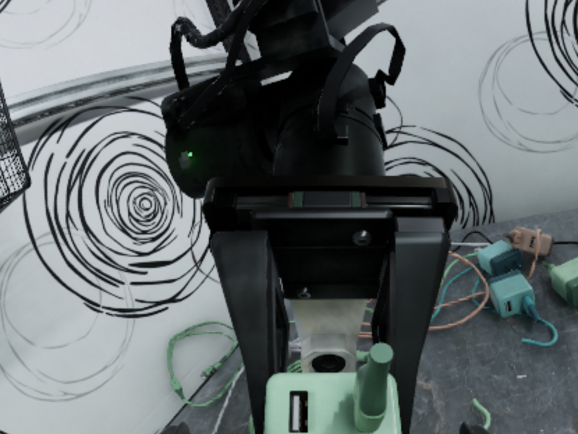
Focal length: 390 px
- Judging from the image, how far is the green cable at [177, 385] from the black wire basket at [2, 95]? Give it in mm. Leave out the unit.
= 392
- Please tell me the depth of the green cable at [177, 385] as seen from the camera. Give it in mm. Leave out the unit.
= 463
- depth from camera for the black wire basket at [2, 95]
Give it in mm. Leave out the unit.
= 223
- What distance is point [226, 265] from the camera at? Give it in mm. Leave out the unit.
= 132
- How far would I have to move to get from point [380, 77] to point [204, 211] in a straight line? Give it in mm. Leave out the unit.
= 135
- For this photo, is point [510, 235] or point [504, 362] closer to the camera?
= point [504, 362]
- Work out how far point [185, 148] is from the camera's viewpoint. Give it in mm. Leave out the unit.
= 228
